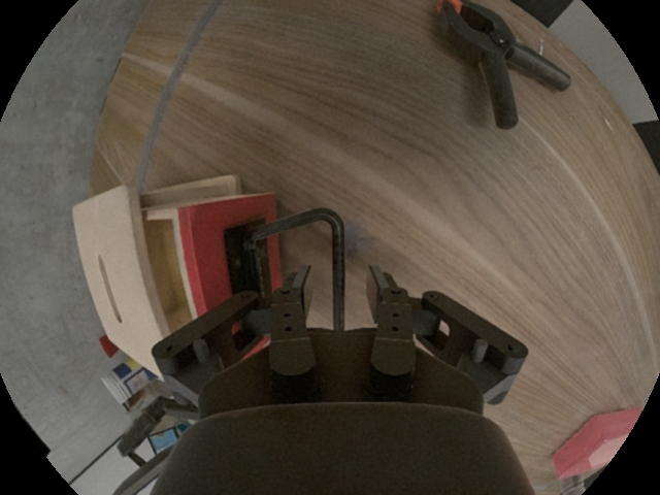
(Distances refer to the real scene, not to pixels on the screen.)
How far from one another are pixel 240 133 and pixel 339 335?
0.187m

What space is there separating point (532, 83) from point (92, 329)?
1.097 m

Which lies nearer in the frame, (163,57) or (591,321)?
(591,321)

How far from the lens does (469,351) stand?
0.249 feet

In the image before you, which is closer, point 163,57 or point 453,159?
point 453,159

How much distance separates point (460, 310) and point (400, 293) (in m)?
0.030

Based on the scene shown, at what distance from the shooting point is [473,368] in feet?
0.219

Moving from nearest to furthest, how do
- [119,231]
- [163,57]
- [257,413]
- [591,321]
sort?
[257,413] < [119,231] < [591,321] < [163,57]

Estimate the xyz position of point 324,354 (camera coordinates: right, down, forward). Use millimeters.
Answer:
(-2, 34, 72)

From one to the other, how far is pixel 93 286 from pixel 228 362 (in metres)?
0.195

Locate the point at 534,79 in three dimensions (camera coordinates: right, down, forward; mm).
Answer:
(157, -128, 106)

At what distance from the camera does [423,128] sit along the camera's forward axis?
0.148 metres

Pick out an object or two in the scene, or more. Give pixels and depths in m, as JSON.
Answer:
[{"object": "black spring clamp", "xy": [486, 54], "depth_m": 0.097}, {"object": "light wooden box", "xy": [156, 239], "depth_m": 0.188}]

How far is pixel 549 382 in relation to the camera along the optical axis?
0.159m

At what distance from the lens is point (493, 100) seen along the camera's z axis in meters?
0.107

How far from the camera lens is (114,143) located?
25.1 cm

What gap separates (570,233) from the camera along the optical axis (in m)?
0.128

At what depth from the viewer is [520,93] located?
4.53 inches
